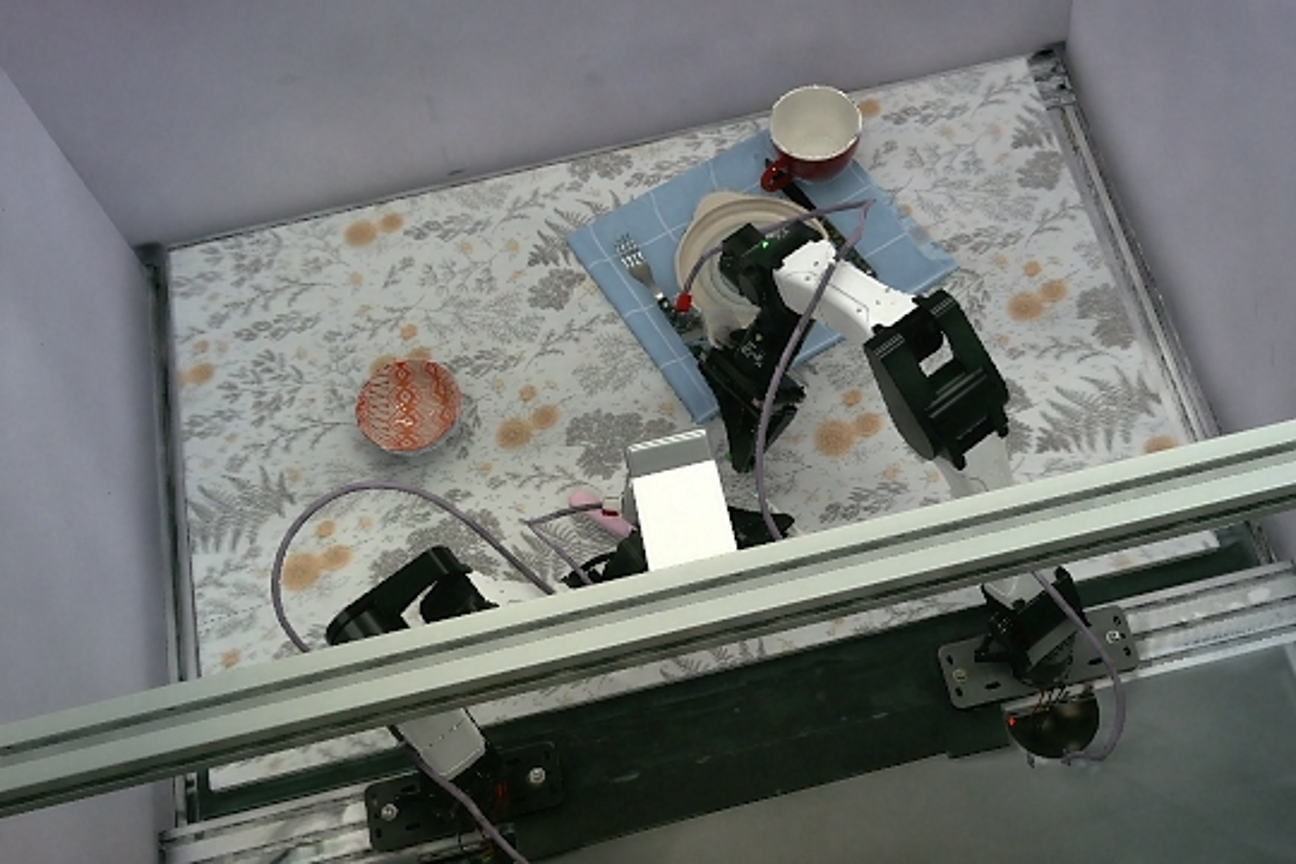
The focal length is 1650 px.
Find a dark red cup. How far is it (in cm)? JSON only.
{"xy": [834, 126], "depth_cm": 203.9}
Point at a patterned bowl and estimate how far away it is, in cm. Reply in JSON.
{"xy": [411, 394], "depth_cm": 190.7}
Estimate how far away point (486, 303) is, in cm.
198.1
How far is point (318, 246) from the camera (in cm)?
203.6
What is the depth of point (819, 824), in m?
1.67
